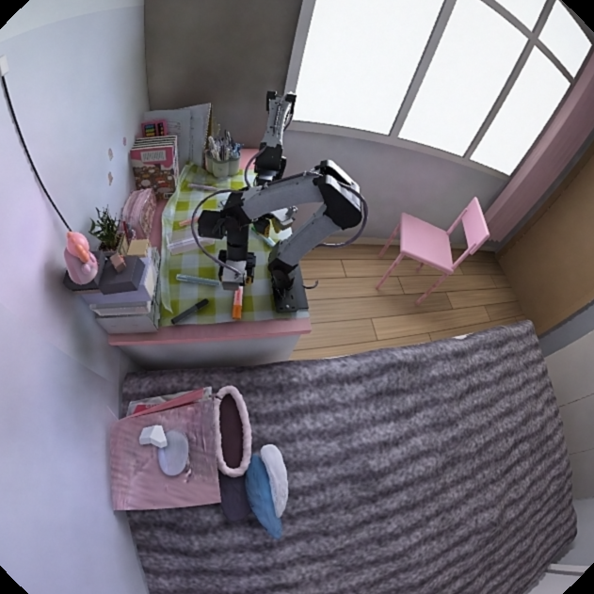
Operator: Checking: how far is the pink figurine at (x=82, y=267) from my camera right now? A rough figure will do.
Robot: Roughly 41 cm.
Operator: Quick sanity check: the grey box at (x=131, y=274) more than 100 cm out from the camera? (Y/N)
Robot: N.
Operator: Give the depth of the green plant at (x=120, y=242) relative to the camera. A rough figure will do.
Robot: Roughly 62 cm.
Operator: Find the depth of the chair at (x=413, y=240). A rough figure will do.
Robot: Roughly 155 cm.
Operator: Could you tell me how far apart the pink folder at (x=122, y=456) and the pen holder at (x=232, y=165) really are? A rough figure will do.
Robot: Roughly 110 cm.
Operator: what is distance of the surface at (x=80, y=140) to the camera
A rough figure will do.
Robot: Roughly 44 cm.
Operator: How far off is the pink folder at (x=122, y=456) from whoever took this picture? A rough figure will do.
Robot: Roughly 51 cm.
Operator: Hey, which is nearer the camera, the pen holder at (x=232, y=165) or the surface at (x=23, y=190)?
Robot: The surface at (x=23, y=190).
